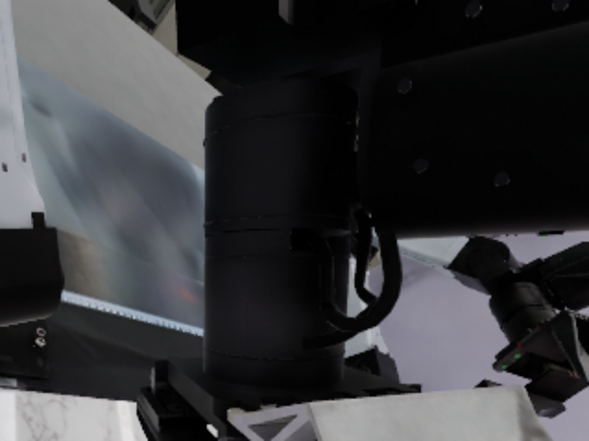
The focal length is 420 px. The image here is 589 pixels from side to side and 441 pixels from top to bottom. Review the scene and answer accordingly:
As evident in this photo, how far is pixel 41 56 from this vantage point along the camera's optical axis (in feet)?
2.572

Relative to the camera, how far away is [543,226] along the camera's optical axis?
0.146m

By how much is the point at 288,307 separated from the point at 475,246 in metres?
0.603

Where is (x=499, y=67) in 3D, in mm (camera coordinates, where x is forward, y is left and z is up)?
(139, -44, 32)

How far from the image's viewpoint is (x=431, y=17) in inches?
5.99

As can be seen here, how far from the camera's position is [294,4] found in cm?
15.2

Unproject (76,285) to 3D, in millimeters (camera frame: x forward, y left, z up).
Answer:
(455, 263, -76)

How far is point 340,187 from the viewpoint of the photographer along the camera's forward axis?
16.7 cm

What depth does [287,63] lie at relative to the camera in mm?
180

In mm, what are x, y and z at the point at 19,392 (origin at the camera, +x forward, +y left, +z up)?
(308, 250, -153)

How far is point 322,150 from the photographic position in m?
0.161

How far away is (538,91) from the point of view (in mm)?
133

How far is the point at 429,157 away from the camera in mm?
140
